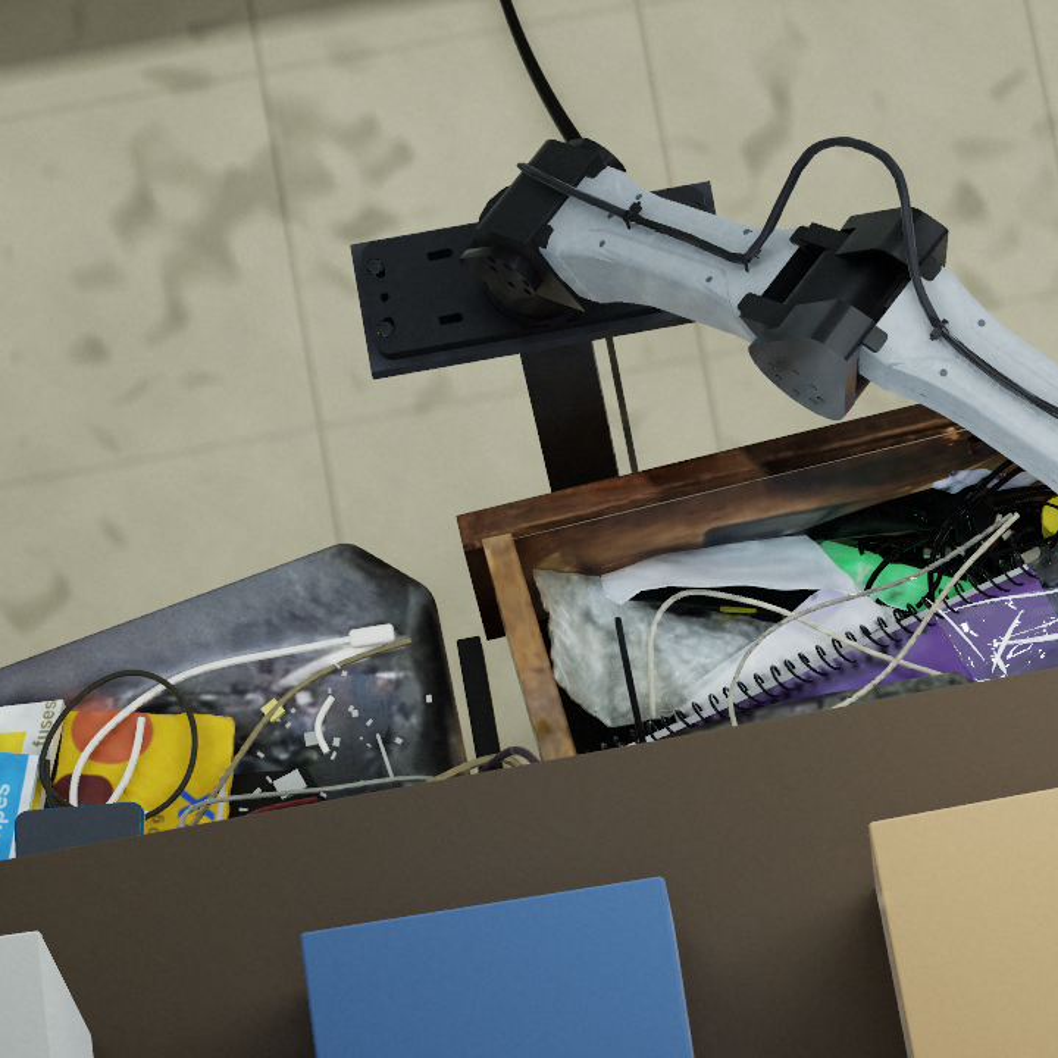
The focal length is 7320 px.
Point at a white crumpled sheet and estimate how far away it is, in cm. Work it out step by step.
Position in the image: (789, 559)
Endpoints: (601, 575), (835, 564)
Apparent size = sqrt((835 - 601)^2 + (575 - 564)^2) = 234 px
Actual size: about 13.8 cm
Depth = focal length * actual size / apparent size = 7320 * 13.8 / 234 = 431.7 cm
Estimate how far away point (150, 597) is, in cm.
500.8
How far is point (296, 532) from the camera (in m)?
5.020
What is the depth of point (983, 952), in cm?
335.6
